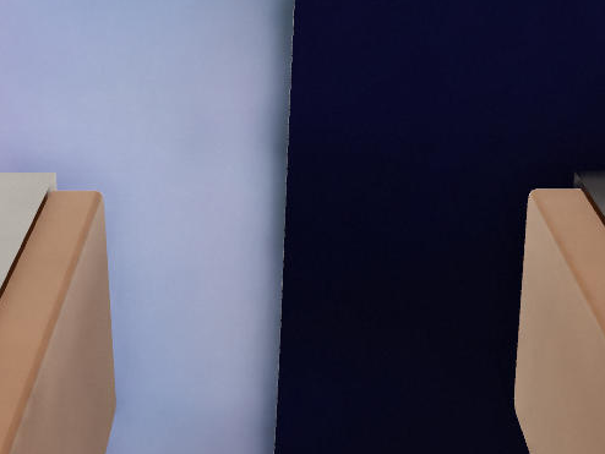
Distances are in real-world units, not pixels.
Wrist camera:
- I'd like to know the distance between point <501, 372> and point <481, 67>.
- ~2.9 centimeters
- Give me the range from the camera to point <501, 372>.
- ~12.1 centimeters
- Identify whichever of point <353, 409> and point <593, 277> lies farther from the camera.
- Point <353, 409>
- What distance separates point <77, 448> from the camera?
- ~7.1 centimeters
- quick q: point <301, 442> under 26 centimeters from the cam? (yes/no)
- Yes
